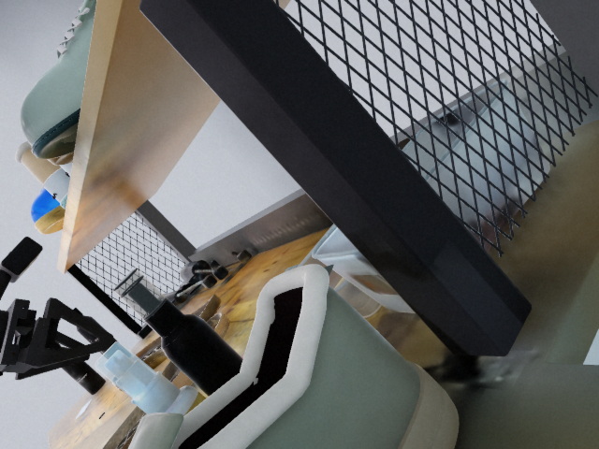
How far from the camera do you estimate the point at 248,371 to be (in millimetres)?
254

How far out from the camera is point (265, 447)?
0.643ft

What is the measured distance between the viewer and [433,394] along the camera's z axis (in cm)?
24.1

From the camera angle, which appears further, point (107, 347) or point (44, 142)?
point (107, 347)

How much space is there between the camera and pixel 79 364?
1.074 metres

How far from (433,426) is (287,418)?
0.072 m

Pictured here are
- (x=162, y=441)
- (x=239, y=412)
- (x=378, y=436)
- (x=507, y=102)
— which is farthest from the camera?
(x=507, y=102)

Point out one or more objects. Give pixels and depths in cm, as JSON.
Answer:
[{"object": "black spray bottle", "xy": [195, 346], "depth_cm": 36.6}]

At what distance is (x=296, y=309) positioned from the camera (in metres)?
0.269

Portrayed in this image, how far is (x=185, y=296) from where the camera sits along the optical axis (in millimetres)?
1146

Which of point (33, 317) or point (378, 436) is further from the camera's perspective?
point (33, 317)

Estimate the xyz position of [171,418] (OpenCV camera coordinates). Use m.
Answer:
(-0.048, 0.072, 0.191)

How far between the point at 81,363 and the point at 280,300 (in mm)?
960

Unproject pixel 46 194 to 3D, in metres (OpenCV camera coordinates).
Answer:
(-0.369, -0.044, 0.748)

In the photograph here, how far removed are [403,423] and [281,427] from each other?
0.059 meters

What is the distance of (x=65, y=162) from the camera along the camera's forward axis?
0.581 metres

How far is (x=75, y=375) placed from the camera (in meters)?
1.069
